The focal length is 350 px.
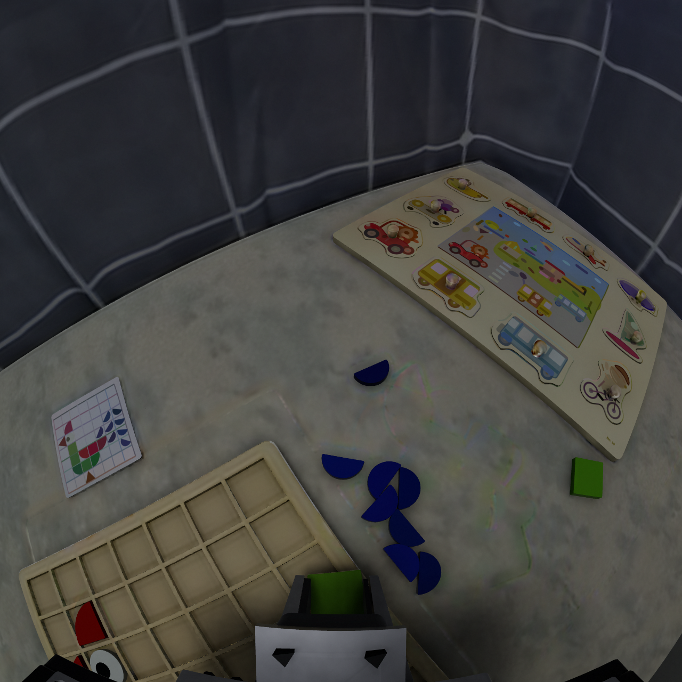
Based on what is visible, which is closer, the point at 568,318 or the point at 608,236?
the point at 568,318

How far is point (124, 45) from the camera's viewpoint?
0.14 meters

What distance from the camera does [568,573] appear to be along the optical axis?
5.87 inches

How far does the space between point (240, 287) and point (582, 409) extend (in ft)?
0.91

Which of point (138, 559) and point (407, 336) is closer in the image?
point (138, 559)

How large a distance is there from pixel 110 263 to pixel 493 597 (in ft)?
1.22

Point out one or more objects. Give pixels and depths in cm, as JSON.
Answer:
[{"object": "blue half disc", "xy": [368, 374], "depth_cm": 22.5}, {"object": "wooden vehicle puzzle board", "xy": [494, 259], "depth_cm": 28.6}, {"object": "hen pattern card", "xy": [103, 428], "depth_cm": 20.3}]

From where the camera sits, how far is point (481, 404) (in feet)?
0.71

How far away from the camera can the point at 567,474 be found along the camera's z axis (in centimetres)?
18.6

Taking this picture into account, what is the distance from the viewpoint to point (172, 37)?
0.499 feet

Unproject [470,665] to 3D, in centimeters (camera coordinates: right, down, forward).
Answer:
(7.0, 17.6, 12.5)

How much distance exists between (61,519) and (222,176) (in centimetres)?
29.0

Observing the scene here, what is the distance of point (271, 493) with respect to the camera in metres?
0.18

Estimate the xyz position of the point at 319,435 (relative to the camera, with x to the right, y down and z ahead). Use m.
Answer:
(-0.013, 0.057, 0.207)

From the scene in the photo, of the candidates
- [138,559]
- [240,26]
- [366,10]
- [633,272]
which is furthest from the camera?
[633,272]

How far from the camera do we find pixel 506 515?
0.17m

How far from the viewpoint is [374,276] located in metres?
0.28

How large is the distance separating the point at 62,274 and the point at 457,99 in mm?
447
